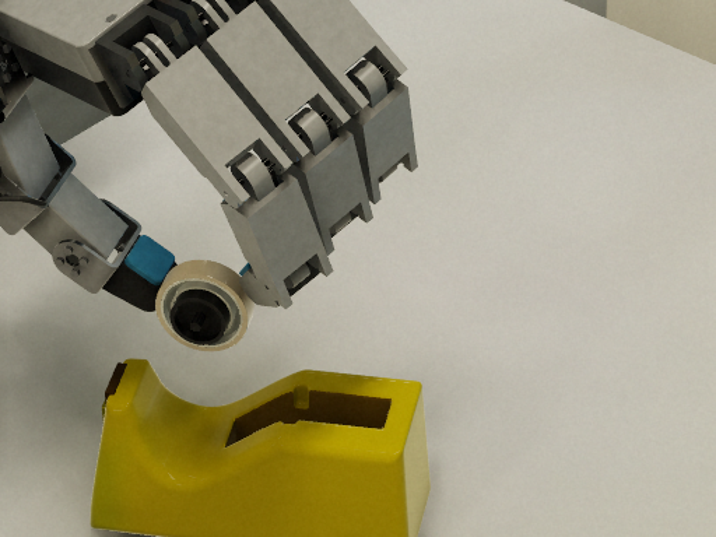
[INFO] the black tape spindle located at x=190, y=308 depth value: 1.21 m
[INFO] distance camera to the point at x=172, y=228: 1.50 m
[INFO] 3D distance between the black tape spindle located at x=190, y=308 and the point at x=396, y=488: 0.13 m
